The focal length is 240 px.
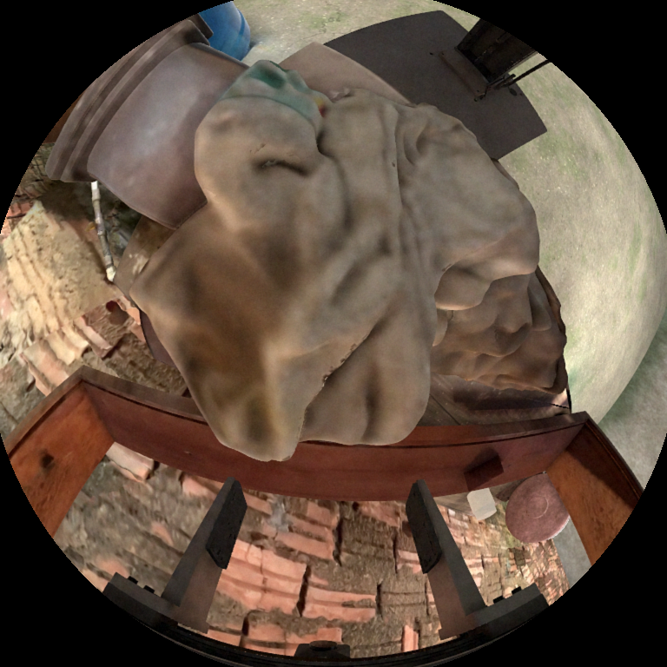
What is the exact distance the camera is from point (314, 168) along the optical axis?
2.47 inches

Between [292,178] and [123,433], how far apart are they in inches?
12.92

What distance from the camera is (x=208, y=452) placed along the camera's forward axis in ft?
0.63

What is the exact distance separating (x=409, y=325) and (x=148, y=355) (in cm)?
58.5

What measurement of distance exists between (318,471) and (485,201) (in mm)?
235

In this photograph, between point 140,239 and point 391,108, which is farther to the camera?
point 140,239

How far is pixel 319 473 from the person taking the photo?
0.20m

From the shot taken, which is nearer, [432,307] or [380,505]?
[432,307]

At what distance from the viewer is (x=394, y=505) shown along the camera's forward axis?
60.4 cm

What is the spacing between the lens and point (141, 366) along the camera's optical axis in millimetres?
406

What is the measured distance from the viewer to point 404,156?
8.6cm

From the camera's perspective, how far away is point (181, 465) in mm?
210

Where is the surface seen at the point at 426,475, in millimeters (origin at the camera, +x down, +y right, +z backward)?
(147, 97, -205)

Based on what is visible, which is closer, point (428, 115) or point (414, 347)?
point (414, 347)

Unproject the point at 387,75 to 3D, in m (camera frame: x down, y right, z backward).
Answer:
(-0.648, 0.136, -0.336)

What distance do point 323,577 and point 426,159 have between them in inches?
24.45

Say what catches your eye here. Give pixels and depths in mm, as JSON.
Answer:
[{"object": "beige cloth", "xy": [322, 229], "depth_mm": 60}, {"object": "small off-white block", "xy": [479, 497], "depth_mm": 282}, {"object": "dark reddish-brown block", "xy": [494, 466], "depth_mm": 194}, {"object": "white water pipe", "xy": [107, 260], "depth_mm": 422}]

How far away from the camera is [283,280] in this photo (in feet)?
0.21
